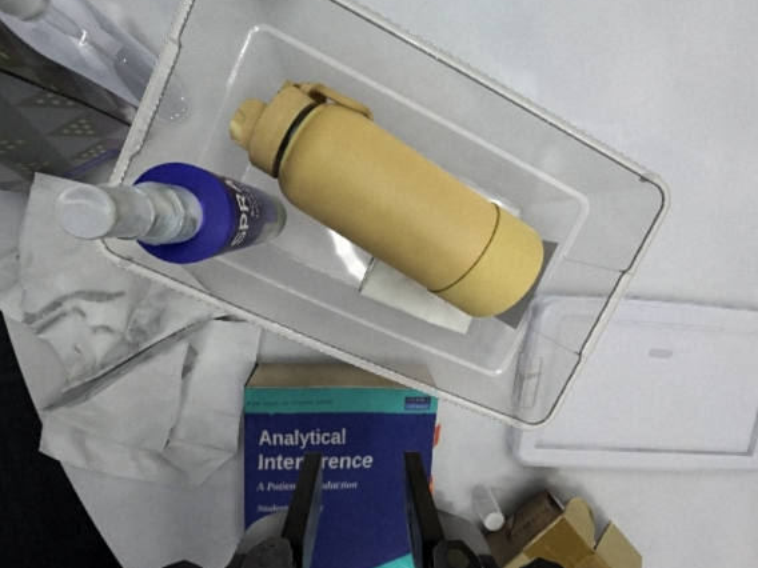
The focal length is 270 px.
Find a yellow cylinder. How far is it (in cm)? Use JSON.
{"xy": [422, 220], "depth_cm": 19.3}
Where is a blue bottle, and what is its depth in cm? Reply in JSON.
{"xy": [232, 214], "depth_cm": 14.1}
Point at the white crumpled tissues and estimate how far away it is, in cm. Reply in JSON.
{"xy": [196, 419], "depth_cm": 27.9}
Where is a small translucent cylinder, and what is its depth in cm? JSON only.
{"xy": [481, 502], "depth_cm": 31.0}
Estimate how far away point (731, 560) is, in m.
0.368
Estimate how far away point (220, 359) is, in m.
0.282
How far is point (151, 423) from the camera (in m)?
0.258
